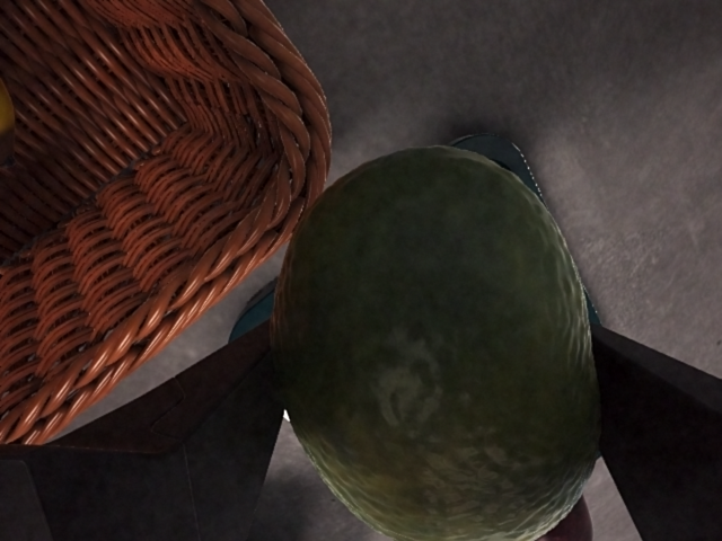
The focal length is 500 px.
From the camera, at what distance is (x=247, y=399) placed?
8.0 cm

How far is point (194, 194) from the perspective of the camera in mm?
159

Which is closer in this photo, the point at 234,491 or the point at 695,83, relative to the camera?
the point at 234,491

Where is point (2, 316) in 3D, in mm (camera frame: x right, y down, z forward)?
(-120, 15, 167)

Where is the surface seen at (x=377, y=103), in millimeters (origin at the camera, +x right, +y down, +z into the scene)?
(7, -69, 204)

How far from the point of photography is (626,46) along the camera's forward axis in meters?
0.232

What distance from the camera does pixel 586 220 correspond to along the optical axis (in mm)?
269

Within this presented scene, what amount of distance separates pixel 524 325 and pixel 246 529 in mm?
57

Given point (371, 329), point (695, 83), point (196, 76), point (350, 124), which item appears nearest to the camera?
point (371, 329)

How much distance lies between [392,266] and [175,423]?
3.4 cm

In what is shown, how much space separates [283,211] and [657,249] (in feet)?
0.836

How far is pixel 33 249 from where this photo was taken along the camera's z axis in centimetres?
17.7

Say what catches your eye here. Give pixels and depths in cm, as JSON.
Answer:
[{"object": "green avocado", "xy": [440, 329], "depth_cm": 6.5}]

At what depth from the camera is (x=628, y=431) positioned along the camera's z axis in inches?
3.39

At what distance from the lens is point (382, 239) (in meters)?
0.068

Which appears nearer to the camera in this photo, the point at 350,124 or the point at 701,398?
the point at 701,398

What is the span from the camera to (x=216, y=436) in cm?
6.8
